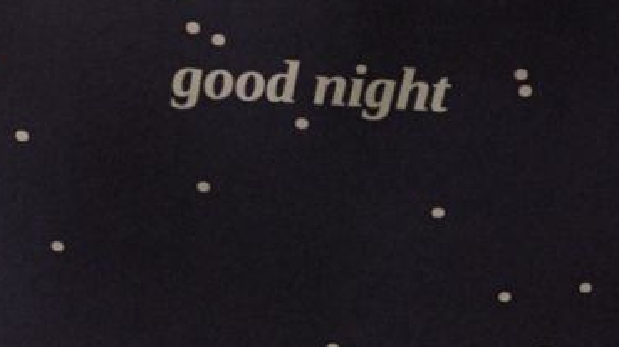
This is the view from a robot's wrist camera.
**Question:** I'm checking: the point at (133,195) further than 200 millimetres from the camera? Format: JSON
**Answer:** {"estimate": false}

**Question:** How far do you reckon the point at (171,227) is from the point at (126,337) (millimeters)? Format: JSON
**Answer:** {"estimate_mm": 14}

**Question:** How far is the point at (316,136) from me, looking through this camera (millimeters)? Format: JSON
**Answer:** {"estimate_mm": 119}

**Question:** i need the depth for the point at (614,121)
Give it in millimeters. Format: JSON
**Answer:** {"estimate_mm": 117}

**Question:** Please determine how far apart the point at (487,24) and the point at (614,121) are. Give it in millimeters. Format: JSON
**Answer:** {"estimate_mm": 16}

